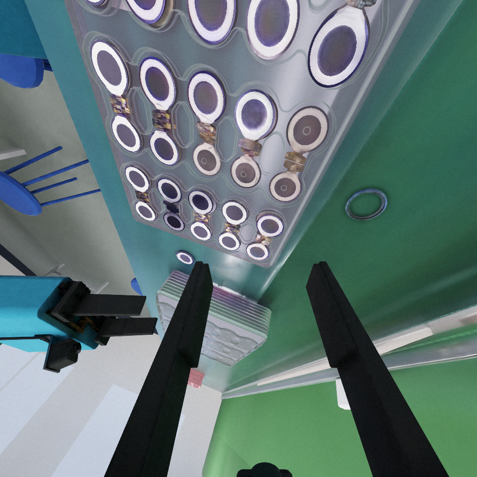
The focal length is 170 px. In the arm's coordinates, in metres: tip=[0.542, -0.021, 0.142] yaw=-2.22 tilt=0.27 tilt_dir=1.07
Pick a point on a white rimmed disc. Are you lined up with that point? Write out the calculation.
White rimmed disc: pixel (256, 116)
Spot straight below the gripper: (285, 177)
Error right in the picture: about -0.040 m
Error up in the picture: about 0.065 m
Picture right, in the arm's axes = (cos(yaw), sin(yaw)) = (cos(-2.22), sin(-2.22)) = (-0.605, -0.797)
Picture up, in the arm's axes = (-sin(yaw), cos(yaw)) = (0.797, -0.605)
Move = error right * picture right + error up * picture up = -0.040 * (-0.605, -0.797) + 0.065 * (0.797, -0.605) = (0.076, -0.007) m
New position = tip + move = (0.542, -0.021) + (0.076, -0.007) = (0.618, -0.028) m
Length of the move = sqrt(0.076^2 + (-0.007)^2) = 0.076 m
Lined up (within 0.02 m)? 0.076 >= 0.02, so no
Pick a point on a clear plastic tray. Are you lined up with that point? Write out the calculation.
Clear plastic tray: pixel (204, 158)
Spot straight below the gripper: (285, 177)
Error right in the picture: about -0.109 m
Error up in the picture: about 0.015 m
Picture right, in the arm's axes = (cos(yaw), sin(yaw)) = (cos(-2.22), sin(-2.22)) = (-0.605, -0.797)
Picture up, in the arm's axes = (-sin(yaw), cos(yaw)) = (0.797, -0.605)
Move = error right * picture right + error up * picture up = -0.109 * (-0.605, -0.797) + 0.015 * (0.797, -0.605) = (0.078, 0.078) m
New position = tip + move = (0.542, -0.021) + (0.078, 0.078) = (0.620, 0.057) m
Length of the move = sqrt(0.078^2 + 0.078^2) = 0.110 m
Lined up (within 0.02 m)? 0.110 >= 0.02, so no
